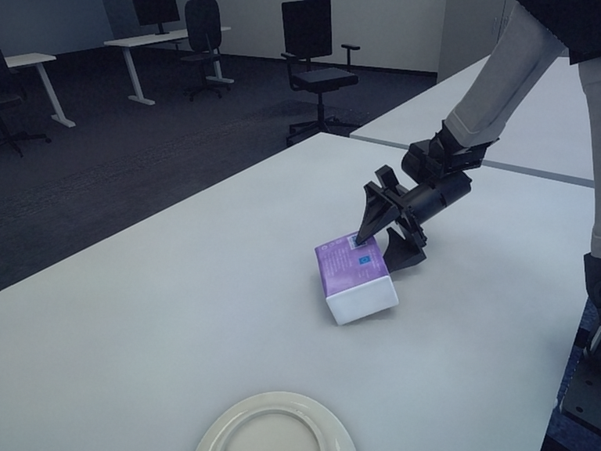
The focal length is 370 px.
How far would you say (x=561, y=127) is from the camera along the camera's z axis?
3.537ft

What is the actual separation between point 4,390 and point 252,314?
341 mm

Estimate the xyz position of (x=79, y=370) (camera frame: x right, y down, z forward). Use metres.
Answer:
(-0.305, 0.201, 0.511)

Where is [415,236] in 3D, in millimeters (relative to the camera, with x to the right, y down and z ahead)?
(179, 18, 576)

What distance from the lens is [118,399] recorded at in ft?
1.539

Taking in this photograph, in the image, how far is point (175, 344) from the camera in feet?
1.760

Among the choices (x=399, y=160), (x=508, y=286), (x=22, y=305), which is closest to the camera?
(x=508, y=286)

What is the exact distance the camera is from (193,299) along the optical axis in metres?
0.612

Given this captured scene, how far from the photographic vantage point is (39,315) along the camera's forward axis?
1.994ft

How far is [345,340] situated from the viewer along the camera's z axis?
51.9cm

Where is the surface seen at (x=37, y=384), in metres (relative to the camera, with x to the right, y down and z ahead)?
(-0.354, 0.214, 0.497)

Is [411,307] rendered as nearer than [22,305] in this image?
Yes

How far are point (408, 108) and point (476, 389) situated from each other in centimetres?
110.6

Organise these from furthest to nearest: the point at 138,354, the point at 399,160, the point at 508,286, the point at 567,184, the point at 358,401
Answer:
the point at 399,160 > the point at 567,184 > the point at 508,286 > the point at 138,354 > the point at 358,401

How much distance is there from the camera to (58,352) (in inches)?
21.27

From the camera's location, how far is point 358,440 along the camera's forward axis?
40.5 centimetres

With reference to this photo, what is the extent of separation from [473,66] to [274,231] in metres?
1.594

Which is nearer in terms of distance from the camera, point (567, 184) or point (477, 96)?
point (477, 96)

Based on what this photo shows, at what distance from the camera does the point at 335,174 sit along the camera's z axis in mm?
963

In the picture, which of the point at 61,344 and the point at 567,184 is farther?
the point at 567,184

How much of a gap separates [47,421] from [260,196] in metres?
0.581

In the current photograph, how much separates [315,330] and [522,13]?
17.85 inches

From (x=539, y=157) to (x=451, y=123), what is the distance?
556 millimetres
